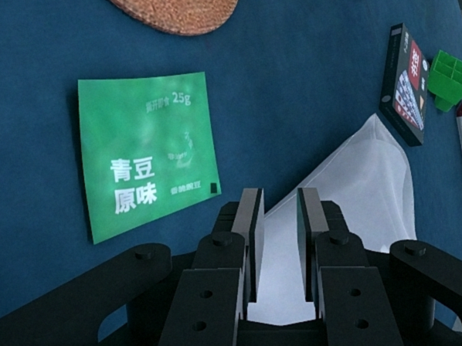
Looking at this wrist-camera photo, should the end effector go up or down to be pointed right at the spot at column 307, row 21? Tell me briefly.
Up, toward the spot at column 307, row 21.
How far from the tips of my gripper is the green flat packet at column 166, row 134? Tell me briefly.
Estimated at 14.6 centimetres.
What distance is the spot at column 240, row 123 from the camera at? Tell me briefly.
Looks like 34.3 centimetres.
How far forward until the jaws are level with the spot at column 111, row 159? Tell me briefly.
Approx. 9.5 centimetres.
